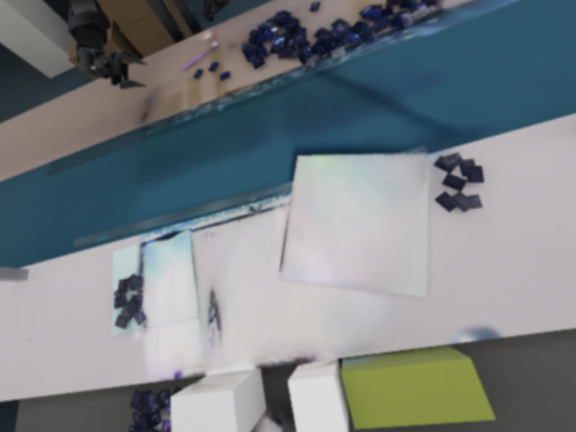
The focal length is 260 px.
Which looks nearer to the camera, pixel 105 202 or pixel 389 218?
pixel 389 218

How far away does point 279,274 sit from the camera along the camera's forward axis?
28.42 inches

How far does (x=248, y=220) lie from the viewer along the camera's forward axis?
0.781 metres

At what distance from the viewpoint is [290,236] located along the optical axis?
742 mm

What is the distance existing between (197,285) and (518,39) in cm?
112.9

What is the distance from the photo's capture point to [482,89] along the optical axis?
0.752 metres

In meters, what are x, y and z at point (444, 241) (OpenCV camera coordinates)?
(0.355, 0.052, 0.673)

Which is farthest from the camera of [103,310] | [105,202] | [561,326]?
[105,202]

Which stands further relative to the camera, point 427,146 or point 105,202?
point 105,202

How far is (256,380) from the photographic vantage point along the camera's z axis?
0.659 metres

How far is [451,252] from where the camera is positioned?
0.664 metres

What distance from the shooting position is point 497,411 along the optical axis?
1.995ft

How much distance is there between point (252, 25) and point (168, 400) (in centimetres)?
130.2

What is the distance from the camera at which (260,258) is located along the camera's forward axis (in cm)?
74.5

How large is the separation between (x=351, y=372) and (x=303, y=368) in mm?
114

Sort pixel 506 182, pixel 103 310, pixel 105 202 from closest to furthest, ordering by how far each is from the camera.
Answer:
pixel 506 182
pixel 103 310
pixel 105 202

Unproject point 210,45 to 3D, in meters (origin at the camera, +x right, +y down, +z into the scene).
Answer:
(-0.334, -0.718, 1.013)

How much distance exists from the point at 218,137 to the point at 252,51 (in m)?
0.354

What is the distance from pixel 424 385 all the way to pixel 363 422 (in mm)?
131

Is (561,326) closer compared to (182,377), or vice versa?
(561,326)

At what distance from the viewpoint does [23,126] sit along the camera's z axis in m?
1.148

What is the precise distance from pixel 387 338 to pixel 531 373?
0.874 feet

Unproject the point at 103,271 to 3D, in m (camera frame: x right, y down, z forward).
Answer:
(-0.635, 0.181, 0.837)
